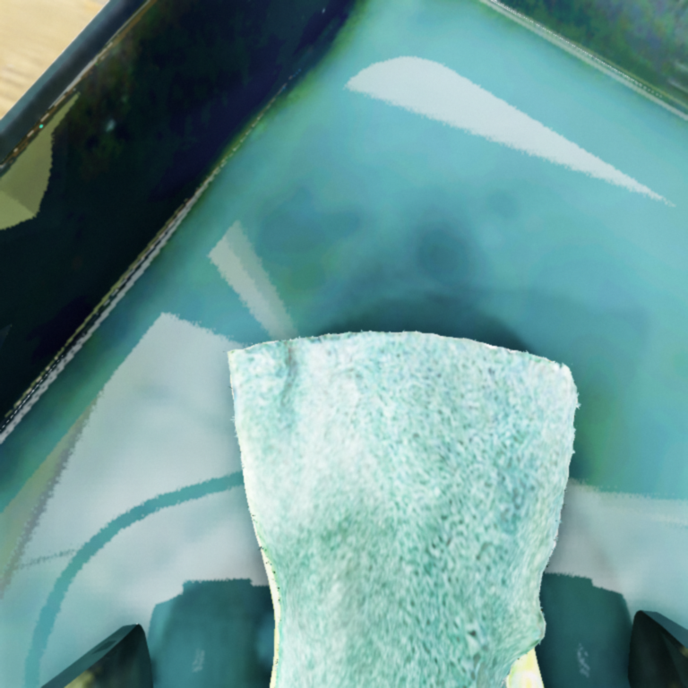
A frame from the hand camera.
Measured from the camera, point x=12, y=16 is 5 in away.
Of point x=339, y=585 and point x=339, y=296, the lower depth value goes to point x=339, y=585.
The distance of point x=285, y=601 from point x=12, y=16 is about 6 in.
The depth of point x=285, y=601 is 3 in.
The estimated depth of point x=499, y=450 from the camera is 3 in.
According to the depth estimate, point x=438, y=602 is 3 in from the camera.
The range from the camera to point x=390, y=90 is 5 in.
